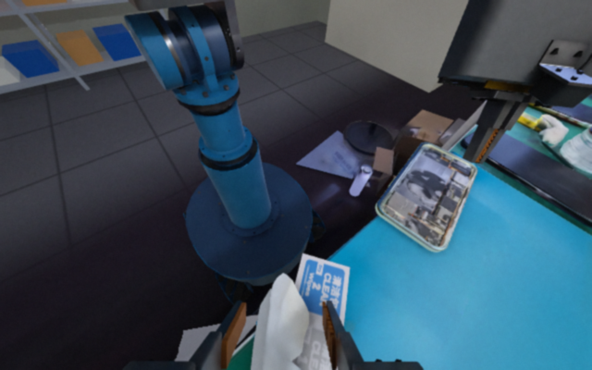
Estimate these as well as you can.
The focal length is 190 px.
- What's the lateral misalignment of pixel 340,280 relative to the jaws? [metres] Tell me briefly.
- I'd say 0.048 meters to the right.
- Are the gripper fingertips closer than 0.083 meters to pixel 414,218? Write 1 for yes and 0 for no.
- 0
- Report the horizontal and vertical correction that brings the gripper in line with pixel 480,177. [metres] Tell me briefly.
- About 0.246 meters to the right and 0.111 meters up.
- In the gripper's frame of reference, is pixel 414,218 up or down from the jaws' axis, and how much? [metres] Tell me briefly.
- Go 0.062 meters up.
